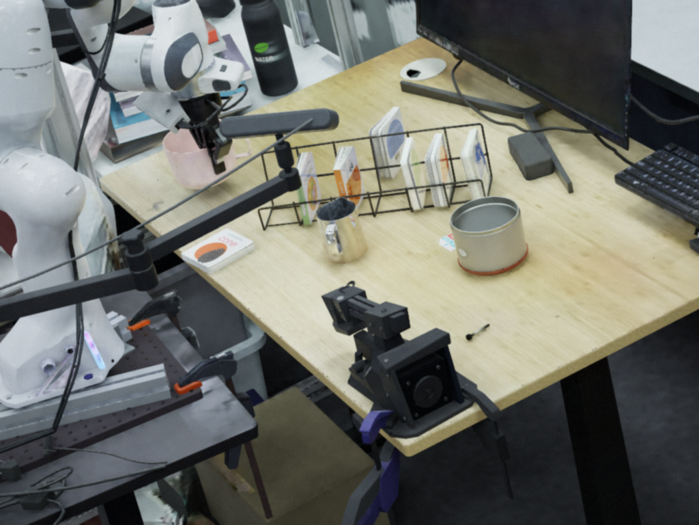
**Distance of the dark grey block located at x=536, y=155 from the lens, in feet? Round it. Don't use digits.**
twelve feet

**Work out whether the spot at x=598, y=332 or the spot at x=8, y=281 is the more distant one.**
the spot at x=8, y=281

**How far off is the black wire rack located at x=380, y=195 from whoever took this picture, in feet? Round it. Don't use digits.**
twelve feet

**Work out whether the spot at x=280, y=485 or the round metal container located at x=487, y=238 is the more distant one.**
the spot at x=280, y=485

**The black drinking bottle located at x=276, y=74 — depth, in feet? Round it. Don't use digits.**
fourteen feet

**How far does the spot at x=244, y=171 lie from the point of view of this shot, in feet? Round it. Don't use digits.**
thirteen feet

